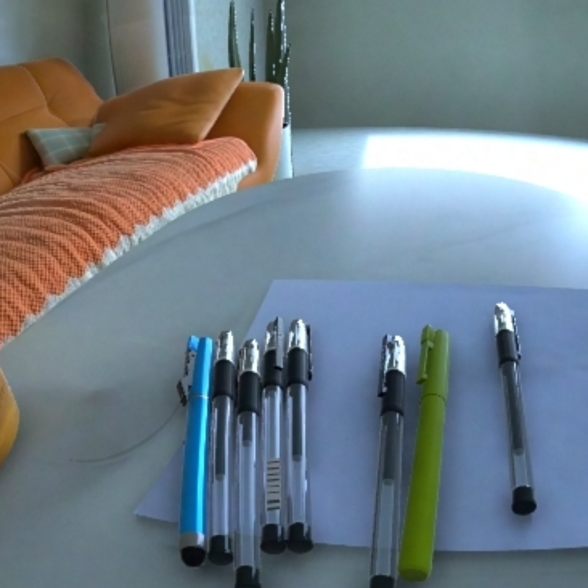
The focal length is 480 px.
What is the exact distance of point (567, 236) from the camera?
384 mm

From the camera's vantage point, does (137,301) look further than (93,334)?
Yes

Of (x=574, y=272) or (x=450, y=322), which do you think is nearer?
(x=450, y=322)

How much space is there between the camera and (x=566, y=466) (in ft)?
0.550

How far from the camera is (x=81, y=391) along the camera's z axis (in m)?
0.265

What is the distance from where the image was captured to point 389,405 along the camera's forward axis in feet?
0.674

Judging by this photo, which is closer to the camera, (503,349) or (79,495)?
(79,495)

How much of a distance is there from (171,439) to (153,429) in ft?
0.044

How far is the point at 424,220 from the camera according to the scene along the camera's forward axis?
0.442 m

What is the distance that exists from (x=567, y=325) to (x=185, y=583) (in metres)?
0.249

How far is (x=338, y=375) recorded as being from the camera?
0.809 ft

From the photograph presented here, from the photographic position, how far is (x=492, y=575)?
0.444 ft

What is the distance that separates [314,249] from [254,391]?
0.196 m

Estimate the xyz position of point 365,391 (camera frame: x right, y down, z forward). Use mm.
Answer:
(35, 48, 232)

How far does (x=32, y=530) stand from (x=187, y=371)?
0.112 m

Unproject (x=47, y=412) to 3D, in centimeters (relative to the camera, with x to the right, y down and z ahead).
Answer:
(-14.5, 6.3, 25.1)

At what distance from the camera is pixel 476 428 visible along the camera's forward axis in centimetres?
19.8
